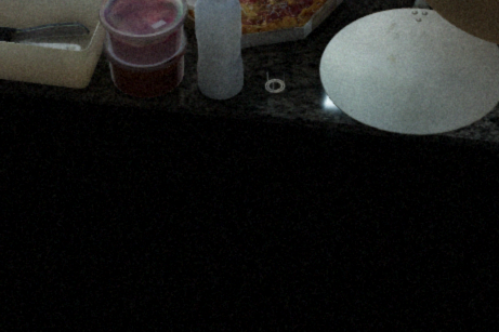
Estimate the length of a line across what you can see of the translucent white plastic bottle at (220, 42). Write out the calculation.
Physical size ≈ 7.4 cm
Opposite edges: (198, 44), (240, 42)
Size in the image = √((240 − 198)² + (44 − 42)²) = 42 px
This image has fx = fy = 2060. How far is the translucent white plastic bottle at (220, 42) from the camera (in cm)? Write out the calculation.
Depth = focal length × physical size / size in the image = 2060 × 7.4 / 42 = 363.0 cm
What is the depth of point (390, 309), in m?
3.978
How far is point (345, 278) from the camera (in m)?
3.941
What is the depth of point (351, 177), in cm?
376.0
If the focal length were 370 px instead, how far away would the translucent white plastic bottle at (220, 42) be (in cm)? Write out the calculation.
Depth = focal length × physical size / size in the image = 370 × 7.4 / 42 = 65.2 cm
